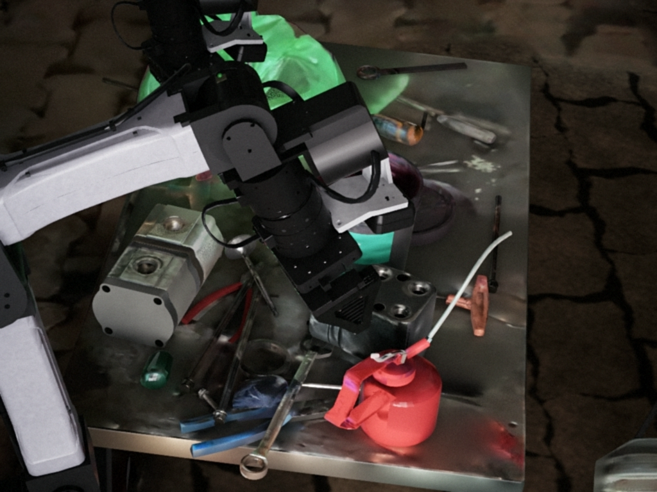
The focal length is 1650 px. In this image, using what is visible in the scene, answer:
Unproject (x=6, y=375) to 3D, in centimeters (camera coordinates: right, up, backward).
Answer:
(-28.1, -11.4, -144.1)

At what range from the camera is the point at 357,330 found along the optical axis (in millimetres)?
1489

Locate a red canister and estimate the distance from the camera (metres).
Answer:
(375, 413), 1.769 metres

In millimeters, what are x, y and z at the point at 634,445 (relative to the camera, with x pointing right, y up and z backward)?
(366, -239, -1972)

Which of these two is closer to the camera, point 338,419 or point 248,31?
point 338,419

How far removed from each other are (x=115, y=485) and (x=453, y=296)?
51.3 cm

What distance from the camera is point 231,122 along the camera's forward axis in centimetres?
131.3

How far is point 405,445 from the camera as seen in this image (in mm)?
1804

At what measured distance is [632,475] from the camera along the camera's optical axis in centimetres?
192.7

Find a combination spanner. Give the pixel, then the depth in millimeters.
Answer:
(274, 430), 1779 millimeters

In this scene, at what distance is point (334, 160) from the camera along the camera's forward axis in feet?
4.488

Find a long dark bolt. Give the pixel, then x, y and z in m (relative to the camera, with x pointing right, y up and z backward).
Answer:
(210, 344), at (-0.136, -0.114, -1.899)

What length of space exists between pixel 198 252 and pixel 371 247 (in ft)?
0.668

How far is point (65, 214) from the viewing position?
1.344m

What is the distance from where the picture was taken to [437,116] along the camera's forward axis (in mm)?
2302

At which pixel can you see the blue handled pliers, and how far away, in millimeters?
[230,443], 1772 millimeters

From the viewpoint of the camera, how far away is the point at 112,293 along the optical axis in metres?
1.870

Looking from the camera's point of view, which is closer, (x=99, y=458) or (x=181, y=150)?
(x=181, y=150)

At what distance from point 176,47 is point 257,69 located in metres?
0.280

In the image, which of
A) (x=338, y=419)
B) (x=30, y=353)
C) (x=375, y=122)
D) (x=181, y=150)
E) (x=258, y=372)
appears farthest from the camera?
(x=375, y=122)

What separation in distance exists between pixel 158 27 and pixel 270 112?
58.0cm
